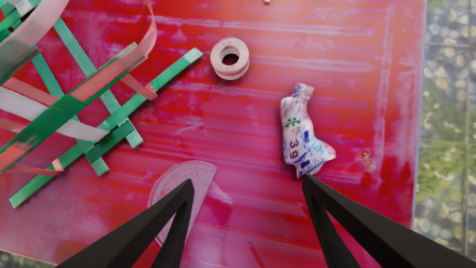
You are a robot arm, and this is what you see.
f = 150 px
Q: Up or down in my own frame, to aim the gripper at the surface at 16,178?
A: It's down in the gripper's frame.
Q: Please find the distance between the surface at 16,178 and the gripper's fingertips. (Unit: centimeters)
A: I estimate 29.7 centimeters.
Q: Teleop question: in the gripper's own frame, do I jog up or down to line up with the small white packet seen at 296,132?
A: Move up.
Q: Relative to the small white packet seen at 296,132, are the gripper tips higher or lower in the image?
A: In the image, the gripper tips appear lower than the small white packet seen at 296,132.
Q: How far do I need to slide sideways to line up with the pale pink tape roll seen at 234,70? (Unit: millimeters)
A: 11 millimeters left, approximately.
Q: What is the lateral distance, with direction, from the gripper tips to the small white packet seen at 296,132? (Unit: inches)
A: I'd say 1.9 inches right.
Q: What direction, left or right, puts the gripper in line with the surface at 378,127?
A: Right!
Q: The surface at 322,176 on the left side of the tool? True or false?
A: False.
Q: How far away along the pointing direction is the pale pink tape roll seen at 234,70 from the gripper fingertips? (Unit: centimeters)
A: That'd be 9.3 centimeters.
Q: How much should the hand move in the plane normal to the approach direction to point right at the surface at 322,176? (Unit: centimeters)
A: The gripper should go 8.1 centimeters right and 3.0 centimeters down.
